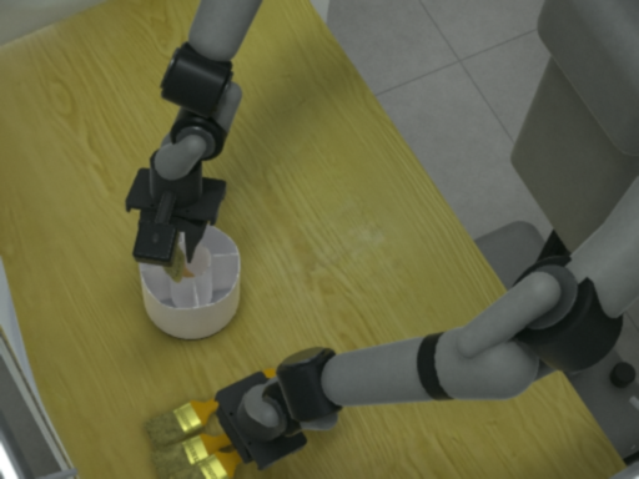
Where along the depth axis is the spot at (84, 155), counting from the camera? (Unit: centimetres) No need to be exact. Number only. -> 171
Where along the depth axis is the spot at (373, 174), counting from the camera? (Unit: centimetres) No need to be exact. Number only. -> 173
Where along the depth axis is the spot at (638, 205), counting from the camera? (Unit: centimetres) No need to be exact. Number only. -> 108
